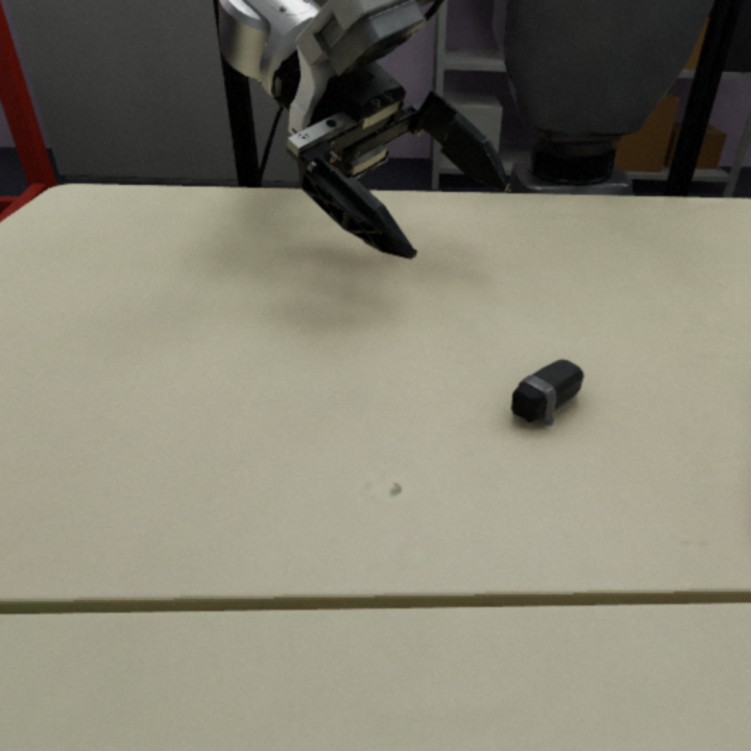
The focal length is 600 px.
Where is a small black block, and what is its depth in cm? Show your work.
Location: (552, 388)
Opposite edges: (527, 375), (564, 404)
Size in the image = sqrt((564 - 527)^2 + (404 - 375)^2) = 47 px
True size ≈ 2.2 cm
Depth = focal length * true size / size in the image = 600 * 2.2 / 47 = 28.1 cm
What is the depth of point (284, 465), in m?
0.245
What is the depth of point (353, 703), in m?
0.169
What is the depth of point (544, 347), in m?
0.324
